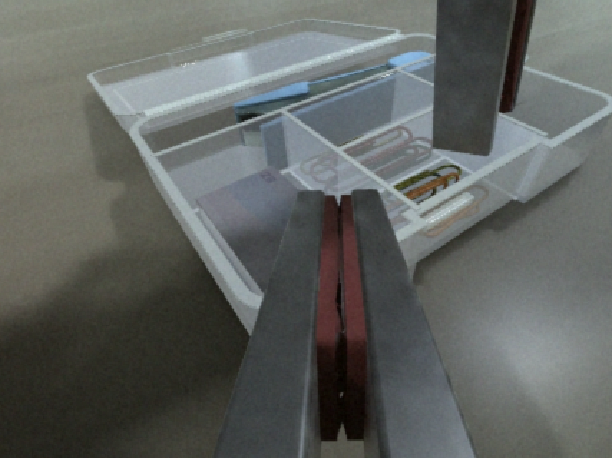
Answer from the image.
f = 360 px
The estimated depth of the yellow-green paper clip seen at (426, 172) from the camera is 127 mm.
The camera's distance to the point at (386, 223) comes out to 57 mm.
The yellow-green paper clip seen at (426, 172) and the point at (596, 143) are 79 mm apart.
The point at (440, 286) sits 100 mm from the camera.
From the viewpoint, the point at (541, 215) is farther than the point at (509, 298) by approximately 21 mm.
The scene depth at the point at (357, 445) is 75 mm.
